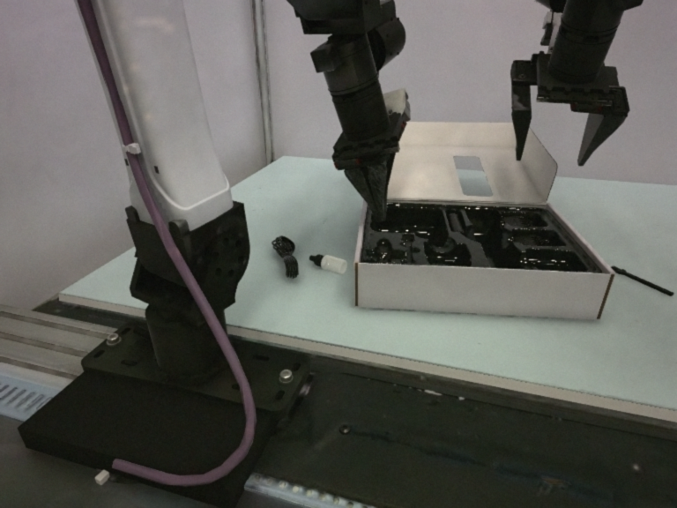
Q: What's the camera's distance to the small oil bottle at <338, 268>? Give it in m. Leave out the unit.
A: 0.573
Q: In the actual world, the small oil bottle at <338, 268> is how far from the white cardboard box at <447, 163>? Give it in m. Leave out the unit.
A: 0.322
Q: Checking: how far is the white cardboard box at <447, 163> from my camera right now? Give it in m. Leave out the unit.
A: 0.765
